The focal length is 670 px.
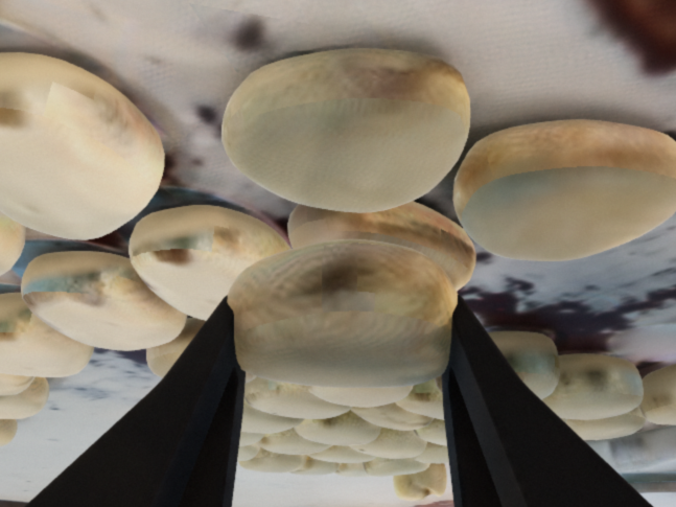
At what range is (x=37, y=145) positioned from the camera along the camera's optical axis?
144 millimetres

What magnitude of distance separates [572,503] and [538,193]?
0.09 metres

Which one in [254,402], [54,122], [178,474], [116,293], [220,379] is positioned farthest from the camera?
[254,402]

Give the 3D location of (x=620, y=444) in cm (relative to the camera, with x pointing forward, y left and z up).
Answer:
(47.5, -20.3, -13.7)

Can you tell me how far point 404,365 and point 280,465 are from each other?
1.183 feet

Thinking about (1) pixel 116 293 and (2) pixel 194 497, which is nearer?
(2) pixel 194 497

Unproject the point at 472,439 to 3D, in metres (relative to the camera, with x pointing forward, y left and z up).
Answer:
(0.128, -0.026, -0.036)

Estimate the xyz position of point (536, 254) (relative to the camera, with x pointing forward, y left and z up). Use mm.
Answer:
(186, -56, 0)

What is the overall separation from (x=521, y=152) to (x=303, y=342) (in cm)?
7.5

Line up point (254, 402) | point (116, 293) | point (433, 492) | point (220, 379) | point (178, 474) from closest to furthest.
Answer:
point (178, 474) → point (220, 379) → point (116, 293) → point (254, 402) → point (433, 492)

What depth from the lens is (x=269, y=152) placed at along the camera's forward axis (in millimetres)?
147

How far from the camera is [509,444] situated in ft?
0.30

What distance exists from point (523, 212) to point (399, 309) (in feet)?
0.20

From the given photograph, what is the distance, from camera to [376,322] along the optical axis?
119mm

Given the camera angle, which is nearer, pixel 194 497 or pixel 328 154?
pixel 194 497

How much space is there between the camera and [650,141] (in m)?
0.16

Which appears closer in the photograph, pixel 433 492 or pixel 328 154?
pixel 328 154

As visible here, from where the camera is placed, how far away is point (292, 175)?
0.15 m

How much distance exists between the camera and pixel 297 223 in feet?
0.63

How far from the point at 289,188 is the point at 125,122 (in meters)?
0.04

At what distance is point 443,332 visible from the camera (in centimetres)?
12.6

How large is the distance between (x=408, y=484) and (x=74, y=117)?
48.6cm

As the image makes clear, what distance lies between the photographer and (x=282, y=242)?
0.22 m
